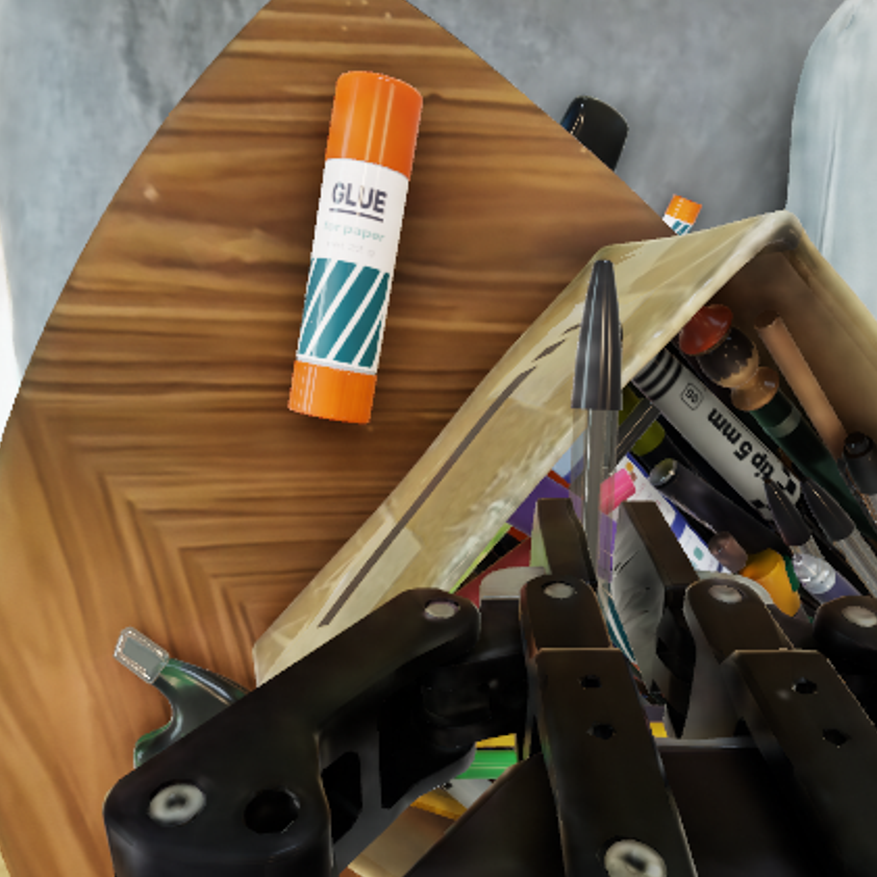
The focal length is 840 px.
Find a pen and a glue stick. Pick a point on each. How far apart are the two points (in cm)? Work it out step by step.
Pen: at (871, 469), depth ≈ 26.9 cm
Glue stick: at (351, 309), depth ≈ 26.2 cm
Offset across the image ≈ 17.4 cm
Depth offset = 26.9 − 26.2 = 0.7 cm
Straight-line distance = √(offset across the image² + depth offset²) = √(17.4² + 0.7²) = 17.4 cm
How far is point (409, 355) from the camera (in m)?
0.298
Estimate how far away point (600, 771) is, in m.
0.085
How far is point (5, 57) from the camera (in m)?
0.681
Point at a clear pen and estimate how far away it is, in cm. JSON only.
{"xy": [592, 482], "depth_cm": 16.5}
